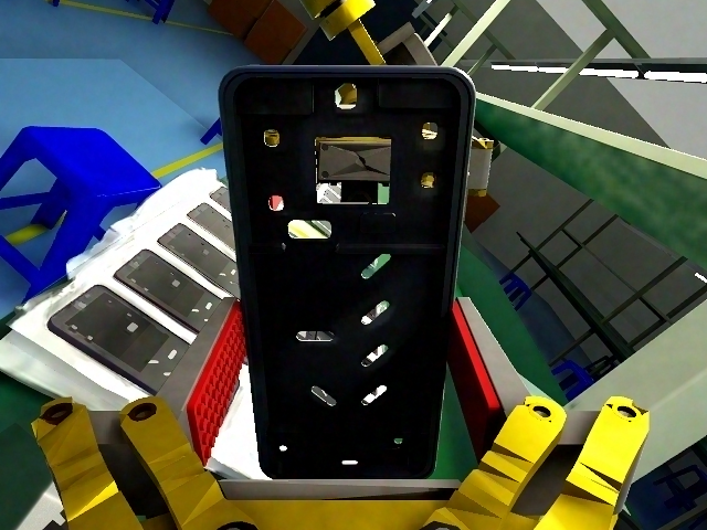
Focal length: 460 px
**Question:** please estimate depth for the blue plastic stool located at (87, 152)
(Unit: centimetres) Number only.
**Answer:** 116.8

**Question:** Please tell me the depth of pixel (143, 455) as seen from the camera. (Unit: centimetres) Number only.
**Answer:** 9.6

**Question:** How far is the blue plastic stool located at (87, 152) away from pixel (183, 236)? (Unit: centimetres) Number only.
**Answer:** 77.8

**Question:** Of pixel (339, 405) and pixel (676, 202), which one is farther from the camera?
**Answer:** pixel (676, 202)

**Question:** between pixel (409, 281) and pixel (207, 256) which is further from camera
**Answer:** pixel (207, 256)

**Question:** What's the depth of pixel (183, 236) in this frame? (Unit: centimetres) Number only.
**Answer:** 58.7

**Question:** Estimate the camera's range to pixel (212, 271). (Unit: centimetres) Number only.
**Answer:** 57.3

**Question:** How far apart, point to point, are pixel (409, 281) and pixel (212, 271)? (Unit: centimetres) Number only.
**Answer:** 45.2

